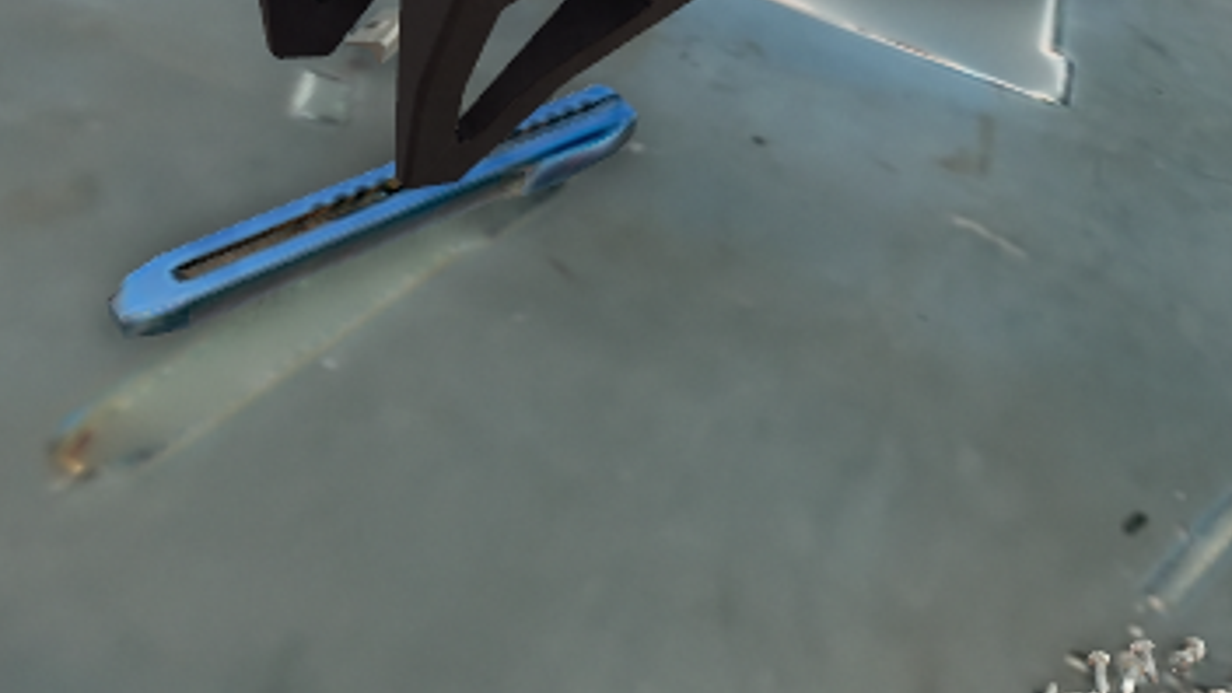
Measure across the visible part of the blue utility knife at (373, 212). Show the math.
Actual span ≈ 12.6 cm
Endpoints: (108, 317), (632, 110)
Span in pixels = √((632 − 108)² + (317 − 110)²) = 563 px
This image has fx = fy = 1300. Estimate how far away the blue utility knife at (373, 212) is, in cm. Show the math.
Distance from the camera = focal length × actual span / span in pixels = 1300 × 12.6 / 563 = 29.1 cm
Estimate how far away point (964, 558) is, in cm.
27.8
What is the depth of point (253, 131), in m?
0.303
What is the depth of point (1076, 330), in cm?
33.3
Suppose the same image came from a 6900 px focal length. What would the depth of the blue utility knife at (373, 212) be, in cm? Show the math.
Distance from the camera = focal length × actual span / span in pixels = 6900 × 12.6 / 563 = 154.4 cm
